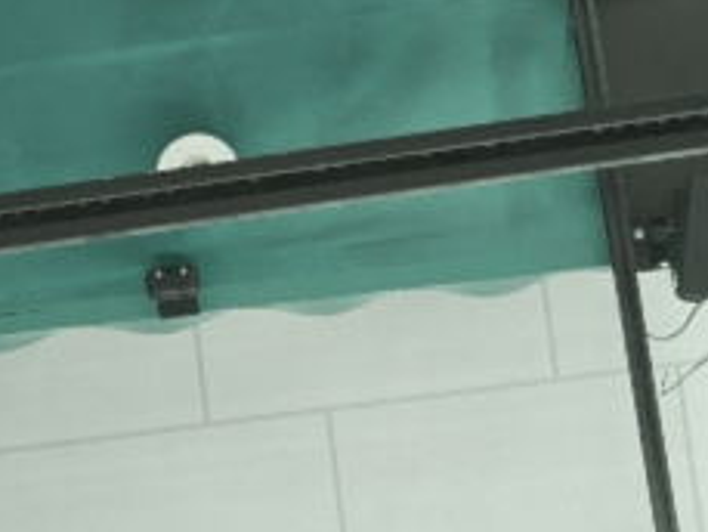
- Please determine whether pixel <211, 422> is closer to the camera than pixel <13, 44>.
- nope
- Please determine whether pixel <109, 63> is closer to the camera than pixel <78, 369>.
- yep
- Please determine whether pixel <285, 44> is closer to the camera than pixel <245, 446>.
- yep
